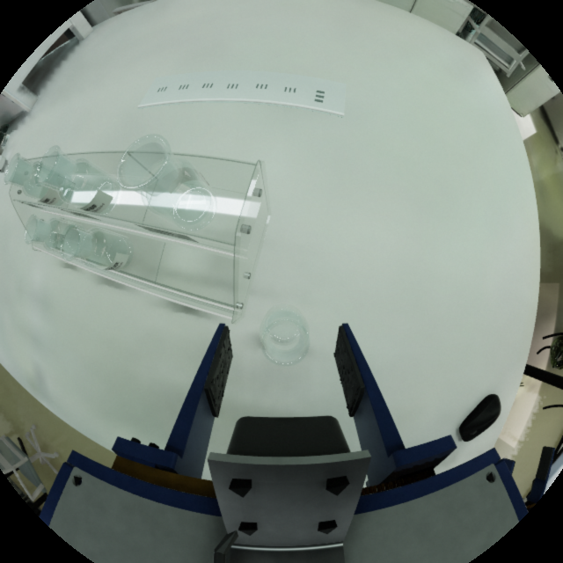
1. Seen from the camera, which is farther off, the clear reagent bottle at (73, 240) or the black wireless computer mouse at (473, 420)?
black wireless computer mouse
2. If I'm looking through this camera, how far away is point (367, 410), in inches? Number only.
3.4
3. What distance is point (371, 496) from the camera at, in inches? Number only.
1.6
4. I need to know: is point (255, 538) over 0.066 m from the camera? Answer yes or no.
no
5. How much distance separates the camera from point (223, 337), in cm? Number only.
12.7
